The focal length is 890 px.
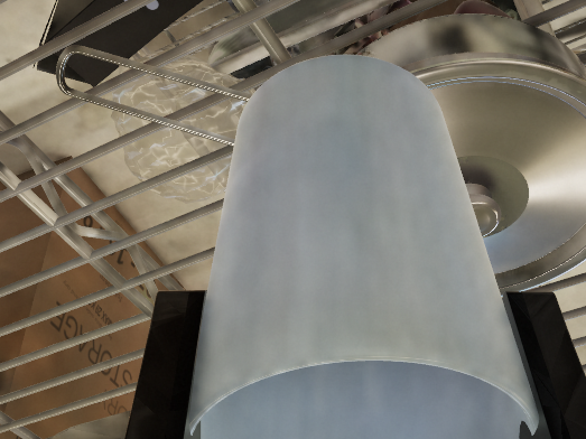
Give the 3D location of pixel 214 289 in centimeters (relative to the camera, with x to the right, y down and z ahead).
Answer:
(-1.1, 1.0, 12.7)

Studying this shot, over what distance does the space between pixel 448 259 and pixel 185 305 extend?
0.039 m

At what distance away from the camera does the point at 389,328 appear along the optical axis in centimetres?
10.6

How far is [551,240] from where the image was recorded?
27.6cm

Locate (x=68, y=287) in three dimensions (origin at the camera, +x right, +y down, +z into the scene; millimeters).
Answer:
(-296, 90, 1175)

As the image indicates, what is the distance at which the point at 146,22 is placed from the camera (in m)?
0.814

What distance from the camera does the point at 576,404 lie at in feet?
0.370

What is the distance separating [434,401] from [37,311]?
1020 millimetres

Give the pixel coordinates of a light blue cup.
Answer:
(341, 280)

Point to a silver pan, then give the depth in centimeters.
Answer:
(436, 41), 23.9 centimeters

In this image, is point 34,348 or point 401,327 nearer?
point 401,327

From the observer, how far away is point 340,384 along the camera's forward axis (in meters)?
0.153

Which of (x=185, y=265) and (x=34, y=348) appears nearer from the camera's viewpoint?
(x=185, y=265)

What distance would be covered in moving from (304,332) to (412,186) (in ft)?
0.105

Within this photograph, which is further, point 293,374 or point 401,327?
point 293,374

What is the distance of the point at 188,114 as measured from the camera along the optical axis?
28.3 centimetres

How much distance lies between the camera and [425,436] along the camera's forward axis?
0.470ft

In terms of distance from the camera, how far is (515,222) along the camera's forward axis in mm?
266

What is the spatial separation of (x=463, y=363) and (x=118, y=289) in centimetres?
25.9
